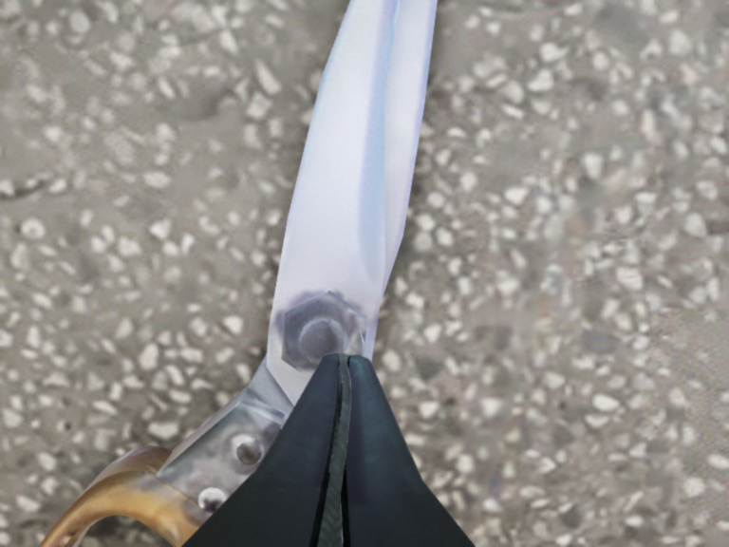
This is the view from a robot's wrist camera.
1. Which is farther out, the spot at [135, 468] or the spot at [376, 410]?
That's the spot at [135, 468].
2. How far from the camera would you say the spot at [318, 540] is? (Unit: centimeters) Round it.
Somewhere near 6 cm.
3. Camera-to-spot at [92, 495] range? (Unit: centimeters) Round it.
12 cm.
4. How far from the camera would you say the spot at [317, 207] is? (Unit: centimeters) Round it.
Estimated at 11 cm.
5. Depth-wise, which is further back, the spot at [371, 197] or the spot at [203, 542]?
the spot at [371, 197]
